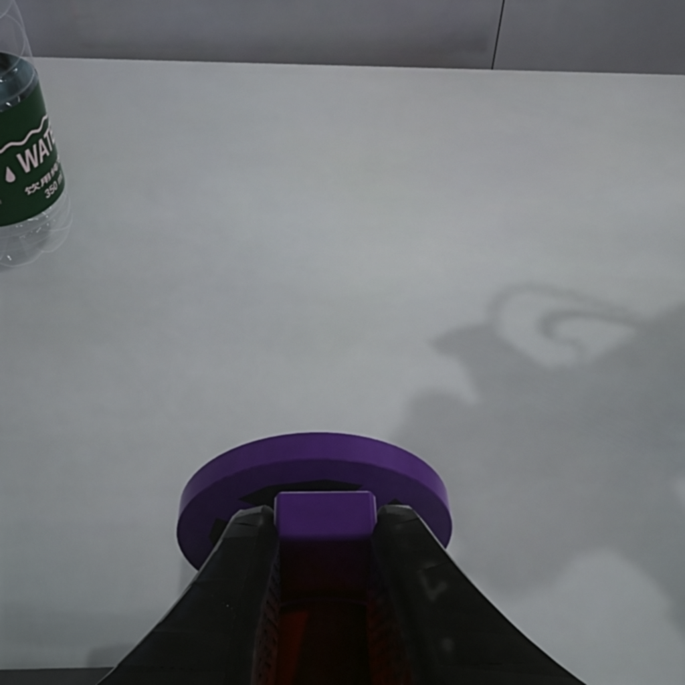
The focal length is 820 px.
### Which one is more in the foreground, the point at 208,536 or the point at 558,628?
The point at 208,536, I think.

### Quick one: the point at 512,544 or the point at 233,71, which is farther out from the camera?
I think the point at 233,71.

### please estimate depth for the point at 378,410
It's roughly 13.5 inches from the lens.

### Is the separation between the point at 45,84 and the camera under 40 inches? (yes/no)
Yes.

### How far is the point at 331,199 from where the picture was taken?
17.4 inches from the camera.

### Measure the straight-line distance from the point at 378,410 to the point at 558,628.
I get 4.3 inches.

